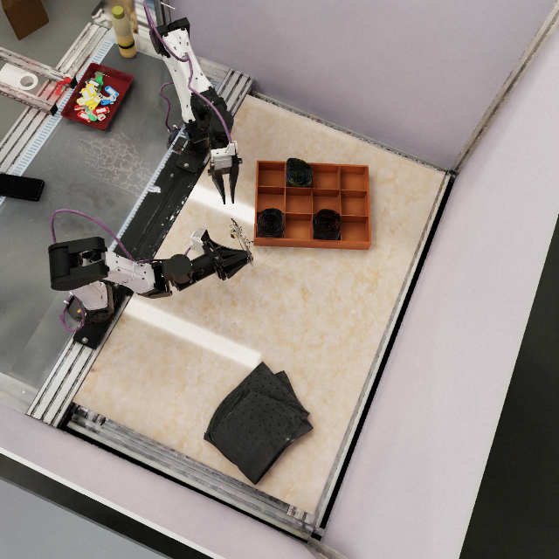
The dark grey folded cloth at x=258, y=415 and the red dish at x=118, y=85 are 1.17 metres apart.
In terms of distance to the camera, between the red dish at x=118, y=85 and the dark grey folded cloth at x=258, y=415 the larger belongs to the red dish.
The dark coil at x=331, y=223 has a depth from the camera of 1.71 metres.
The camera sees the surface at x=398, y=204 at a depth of 1.82 metres.
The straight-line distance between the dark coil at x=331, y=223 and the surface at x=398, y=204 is 0.25 metres.
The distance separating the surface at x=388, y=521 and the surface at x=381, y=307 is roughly 0.82 metres.
